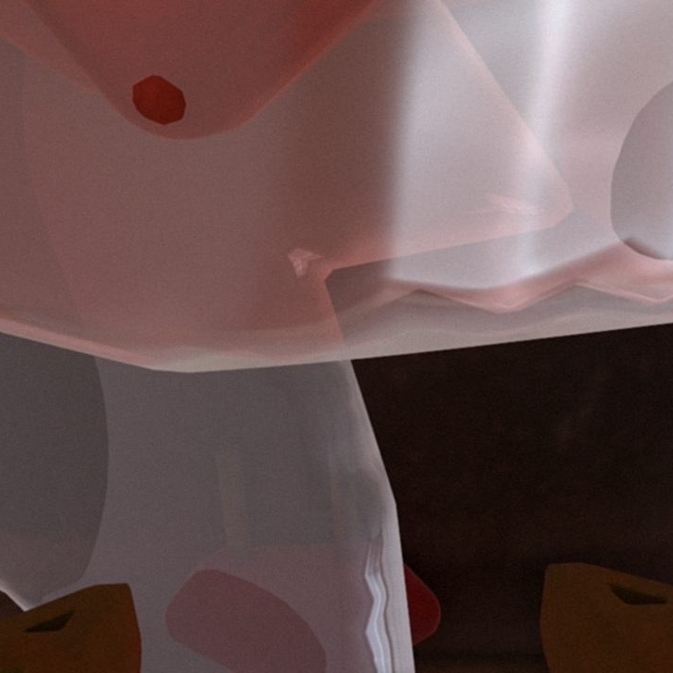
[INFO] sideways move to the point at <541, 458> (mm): 30 to the right
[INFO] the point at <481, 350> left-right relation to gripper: right
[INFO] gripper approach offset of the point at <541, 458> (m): 0.011
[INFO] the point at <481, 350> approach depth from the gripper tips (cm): 1.0
